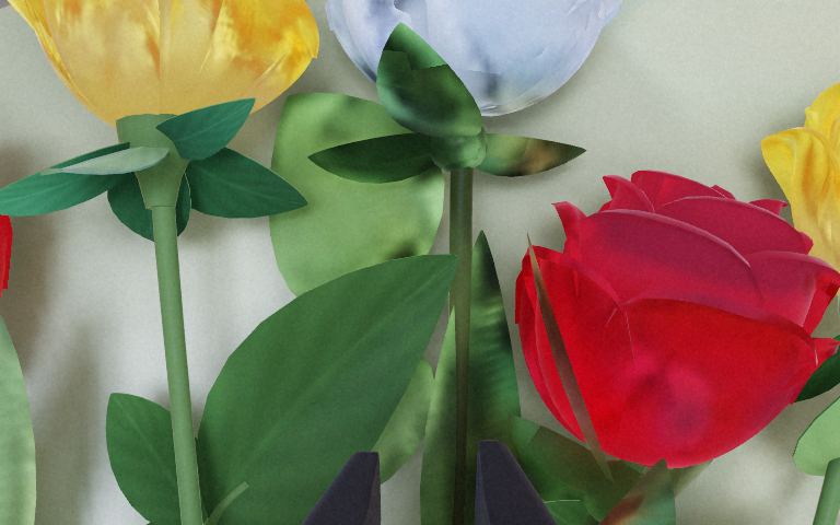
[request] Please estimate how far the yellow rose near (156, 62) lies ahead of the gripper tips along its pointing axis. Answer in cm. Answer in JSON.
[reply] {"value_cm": 5}
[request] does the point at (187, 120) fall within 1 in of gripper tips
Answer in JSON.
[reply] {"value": false}
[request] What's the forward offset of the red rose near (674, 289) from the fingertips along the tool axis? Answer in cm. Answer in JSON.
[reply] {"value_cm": 3}
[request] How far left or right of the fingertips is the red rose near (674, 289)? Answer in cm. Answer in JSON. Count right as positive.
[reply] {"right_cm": 4}
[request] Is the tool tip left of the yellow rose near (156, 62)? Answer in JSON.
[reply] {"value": false}
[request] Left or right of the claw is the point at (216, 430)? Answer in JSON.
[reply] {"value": "left"}
